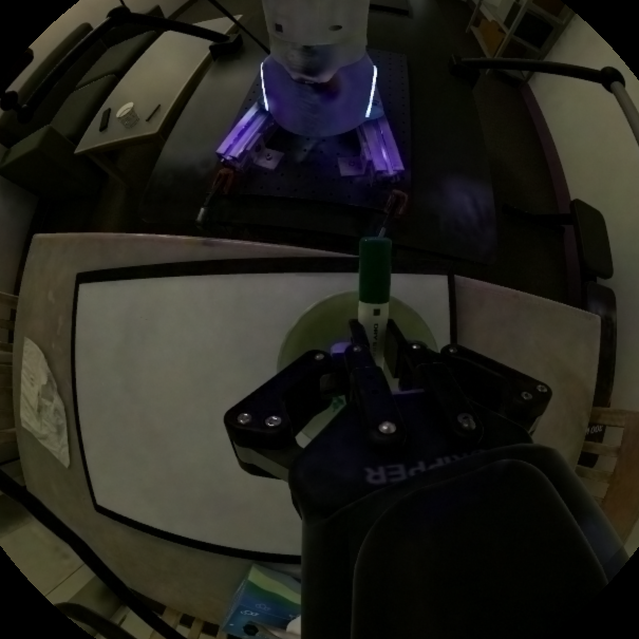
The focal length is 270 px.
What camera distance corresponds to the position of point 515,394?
0.276 feet

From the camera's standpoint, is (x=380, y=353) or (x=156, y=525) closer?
(x=380, y=353)

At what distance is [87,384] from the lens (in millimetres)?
312

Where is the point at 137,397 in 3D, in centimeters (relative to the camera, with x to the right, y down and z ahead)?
(-25.1, 11.0, 30.9)

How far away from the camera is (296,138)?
1.192 feet

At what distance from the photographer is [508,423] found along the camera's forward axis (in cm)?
7.4

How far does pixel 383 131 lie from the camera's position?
0.314 meters

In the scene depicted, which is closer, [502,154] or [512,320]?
[512,320]

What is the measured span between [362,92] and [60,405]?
0.687m

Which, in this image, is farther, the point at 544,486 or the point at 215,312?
the point at 215,312

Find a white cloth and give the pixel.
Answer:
(33, 412)

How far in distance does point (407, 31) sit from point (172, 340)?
0.926 m

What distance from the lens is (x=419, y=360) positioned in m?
0.113

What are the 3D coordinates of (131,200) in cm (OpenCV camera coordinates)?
(-104.7, -65.6, 115.8)

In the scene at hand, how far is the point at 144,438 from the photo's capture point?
11.95 inches

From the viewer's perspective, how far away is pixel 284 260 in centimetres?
31.8

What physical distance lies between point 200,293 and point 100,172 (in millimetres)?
1632

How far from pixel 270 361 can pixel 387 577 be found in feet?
0.975
